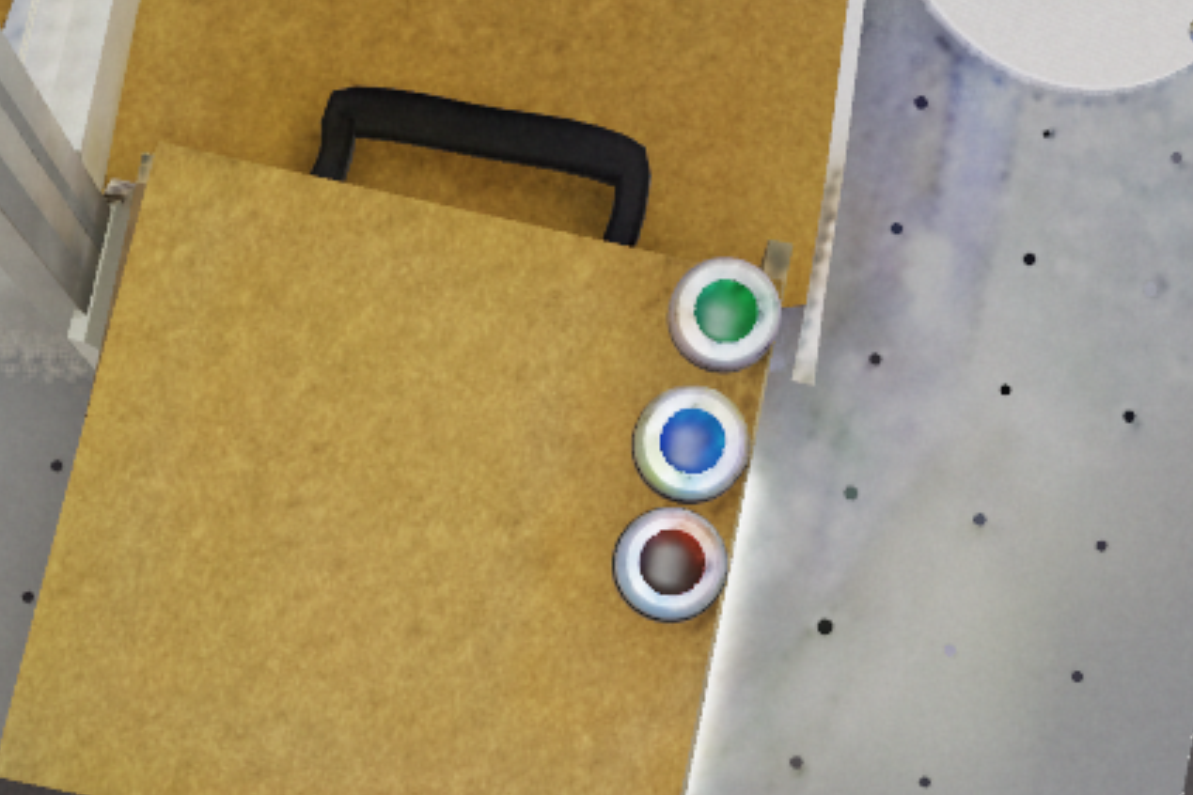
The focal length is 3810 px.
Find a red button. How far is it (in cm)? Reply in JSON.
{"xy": [647, 604], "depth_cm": 232.8}
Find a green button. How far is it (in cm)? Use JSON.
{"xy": [700, 274], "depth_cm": 235.4}
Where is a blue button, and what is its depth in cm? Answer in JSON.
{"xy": [650, 421], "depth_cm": 234.0}
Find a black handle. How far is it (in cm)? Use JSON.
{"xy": [472, 128], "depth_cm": 246.6}
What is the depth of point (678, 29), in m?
2.644
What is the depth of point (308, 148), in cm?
262.8
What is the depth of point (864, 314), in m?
2.815
